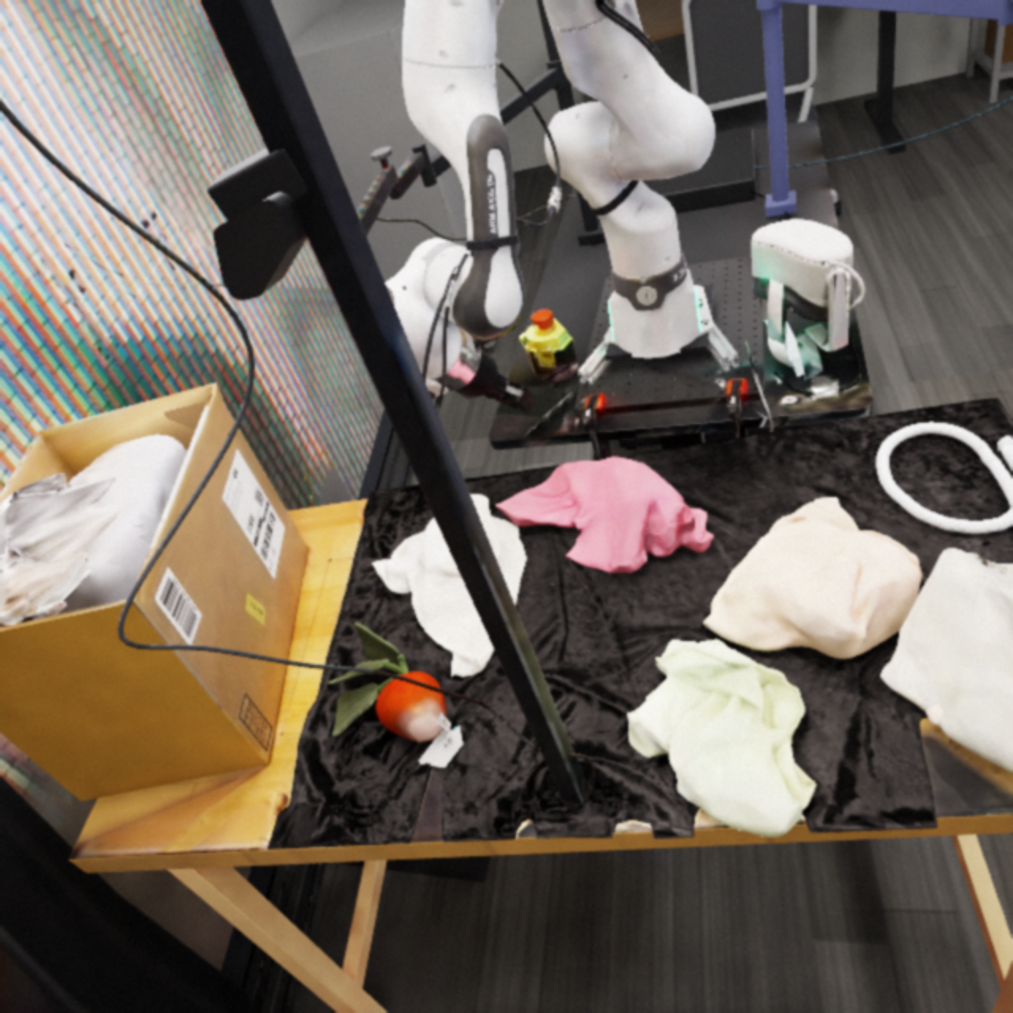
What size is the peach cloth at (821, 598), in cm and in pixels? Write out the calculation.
Real size ≈ 18.1 cm
Edge pixels: (752, 548), (882, 642)
Size in the image = √((882 - 752)² + (642 - 548)²) = 160 px
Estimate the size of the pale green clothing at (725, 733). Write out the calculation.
Real size ≈ 18.0 cm
Edge pixels: (650, 694), (813, 780)
Size in the image = √((813 - 650)² + (780 - 694)²) = 184 px
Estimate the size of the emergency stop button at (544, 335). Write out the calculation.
Real size ≈ 13.1 cm
Edge pixels: (536, 310), (560, 381)
Size in the image = √((560 - 536)² + (381 - 310)²) = 75 px
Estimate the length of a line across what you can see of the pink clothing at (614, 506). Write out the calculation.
Real size ≈ 17.0 cm
Edge pixels: (578, 563), (642, 463)
Size in the image = √((642 - 578)² + (563 - 463)²) = 119 px
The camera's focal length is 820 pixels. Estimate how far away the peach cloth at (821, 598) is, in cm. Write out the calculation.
Distance = focal length · real size / size in the image = 820 · 18.1 / 160 = 92.8 cm
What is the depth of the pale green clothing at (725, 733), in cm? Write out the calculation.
Distance = focal length · real size / size in the image = 820 · 18.0 / 184 = 80.2 cm
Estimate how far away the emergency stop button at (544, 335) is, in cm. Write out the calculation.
Distance = focal length · real size / size in the image = 820 · 13.1 / 75 = 143.2 cm
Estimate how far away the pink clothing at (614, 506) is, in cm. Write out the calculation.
Distance = focal length · real size / size in the image = 820 · 17.0 / 119 = 117.1 cm
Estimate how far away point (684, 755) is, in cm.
81.6
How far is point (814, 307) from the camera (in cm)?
117.5
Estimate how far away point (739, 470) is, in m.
1.161
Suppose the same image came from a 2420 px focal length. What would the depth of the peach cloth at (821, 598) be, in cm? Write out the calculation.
Distance = focal length · real size / size in the image = 2420 · 18.1 / 160 = 273.8 cm
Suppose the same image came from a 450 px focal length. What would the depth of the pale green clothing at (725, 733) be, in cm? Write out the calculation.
Distance = focal length · real size / size in the image = 450 · 18.0 / 184 = 44.0 cm
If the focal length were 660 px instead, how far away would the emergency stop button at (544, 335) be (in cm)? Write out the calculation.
Distance = focal length · real size / size in the image = 660 · 13.1 / 75 = 115.3 cm
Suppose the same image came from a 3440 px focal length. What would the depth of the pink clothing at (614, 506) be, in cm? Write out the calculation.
Distance = focal length · real size / size in the image = 3440 · 17.0 / 119 = 491.4 cm
